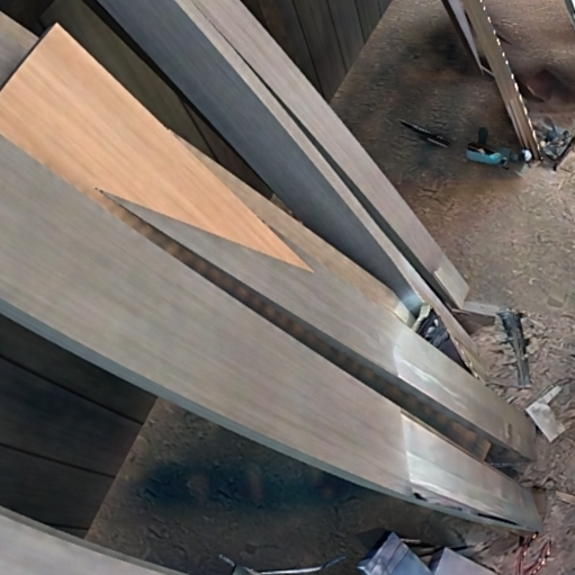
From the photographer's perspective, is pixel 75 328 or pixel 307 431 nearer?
pixel 75 328

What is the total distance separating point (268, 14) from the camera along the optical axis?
1.640 meters

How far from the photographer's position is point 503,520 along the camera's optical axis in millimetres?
1223

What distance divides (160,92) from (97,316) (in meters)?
1.044

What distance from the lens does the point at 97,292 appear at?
59.6 centimetres

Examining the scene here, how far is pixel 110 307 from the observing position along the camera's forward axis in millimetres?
605

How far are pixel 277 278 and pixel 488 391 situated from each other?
752 millimetres

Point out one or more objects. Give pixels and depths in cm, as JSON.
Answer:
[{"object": "leaning plank", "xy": [213, 7], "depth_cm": 97.6}]

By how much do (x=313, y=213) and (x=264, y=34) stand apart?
0.373m

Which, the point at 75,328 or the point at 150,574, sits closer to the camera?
the point at 150,574

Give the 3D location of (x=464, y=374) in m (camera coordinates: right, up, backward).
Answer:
(0.394, -0.195, -1.248)

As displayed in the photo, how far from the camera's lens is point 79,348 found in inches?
23.86

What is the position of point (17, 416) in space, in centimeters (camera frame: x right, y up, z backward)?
(-69.7, -33.4, -136.3)

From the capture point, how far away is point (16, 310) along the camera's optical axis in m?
0.534

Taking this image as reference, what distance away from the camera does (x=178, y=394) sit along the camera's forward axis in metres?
0.655

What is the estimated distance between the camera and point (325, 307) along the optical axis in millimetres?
912

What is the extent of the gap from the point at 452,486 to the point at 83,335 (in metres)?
0.829
